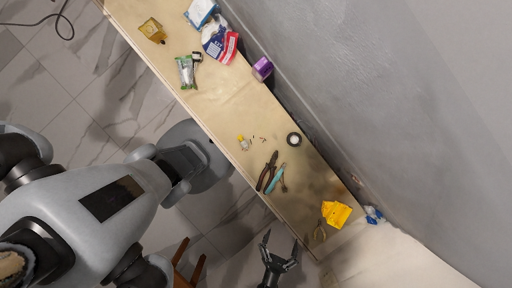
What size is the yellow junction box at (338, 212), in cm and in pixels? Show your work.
Real size ≈ 10.6 cm
Edges: (331, 225), (344, 204)
Size in pixels = √((344 − 331)² + (225 − 204)²) = 25 px
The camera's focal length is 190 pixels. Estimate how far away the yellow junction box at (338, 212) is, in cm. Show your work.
Distance from the camera = focal length × real size / size in pixels = 190 × 10.6 / 25 = 80.6 cm
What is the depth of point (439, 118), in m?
0.274
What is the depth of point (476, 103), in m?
0.216
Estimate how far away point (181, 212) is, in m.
1.821
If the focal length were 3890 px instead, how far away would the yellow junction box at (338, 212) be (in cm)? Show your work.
Distance from the camera = focal length × real size / size in pixels = 3890 × 10.6 / 25 = 1649.4 cm
